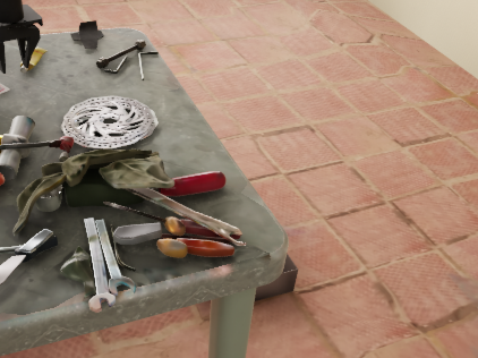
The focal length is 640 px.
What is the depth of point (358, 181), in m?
2.334
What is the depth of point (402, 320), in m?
1.829
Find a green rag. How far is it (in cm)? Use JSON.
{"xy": [137, 171], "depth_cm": 94.1}
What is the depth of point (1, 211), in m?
0.938
